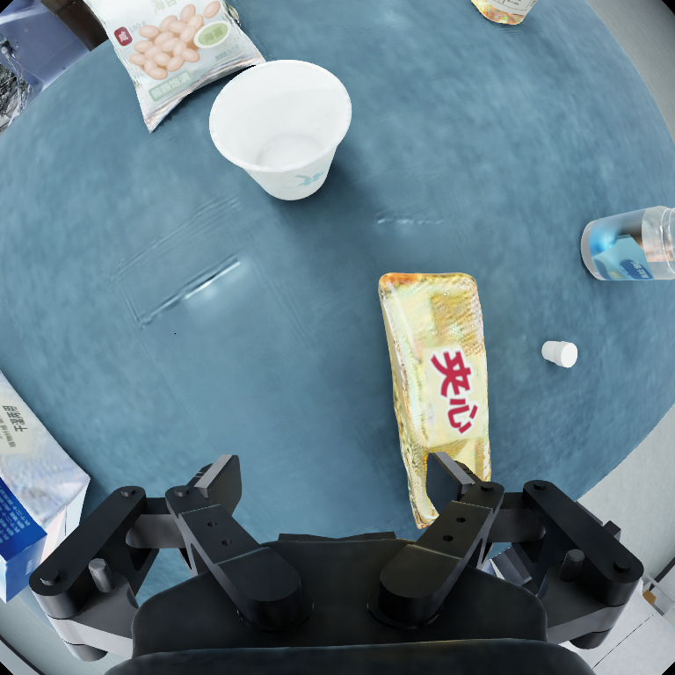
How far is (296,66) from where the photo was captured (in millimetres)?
132

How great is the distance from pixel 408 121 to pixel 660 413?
477 mm

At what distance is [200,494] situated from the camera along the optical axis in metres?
0.09

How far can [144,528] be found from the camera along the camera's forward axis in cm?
7.8

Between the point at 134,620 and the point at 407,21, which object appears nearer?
the point at 134,620

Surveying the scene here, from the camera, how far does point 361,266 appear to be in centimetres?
22.8

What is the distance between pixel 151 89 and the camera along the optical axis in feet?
0.57

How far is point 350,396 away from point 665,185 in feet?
1.64

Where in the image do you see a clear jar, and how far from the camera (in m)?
(620, 250), 0.182 m

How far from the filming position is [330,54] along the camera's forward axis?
204mm

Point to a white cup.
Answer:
[256,122]

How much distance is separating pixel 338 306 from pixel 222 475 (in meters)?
0.15

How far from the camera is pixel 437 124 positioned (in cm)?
21.7

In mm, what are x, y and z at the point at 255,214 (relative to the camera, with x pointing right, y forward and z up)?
(-60, 219, 90)

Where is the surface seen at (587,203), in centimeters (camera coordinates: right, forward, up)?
(24.8, 23.2, 13.3)

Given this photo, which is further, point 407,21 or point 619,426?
point 619,426

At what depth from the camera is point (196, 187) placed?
213 mm

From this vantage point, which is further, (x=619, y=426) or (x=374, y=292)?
(x=619, y=426)

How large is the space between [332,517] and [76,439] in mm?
257
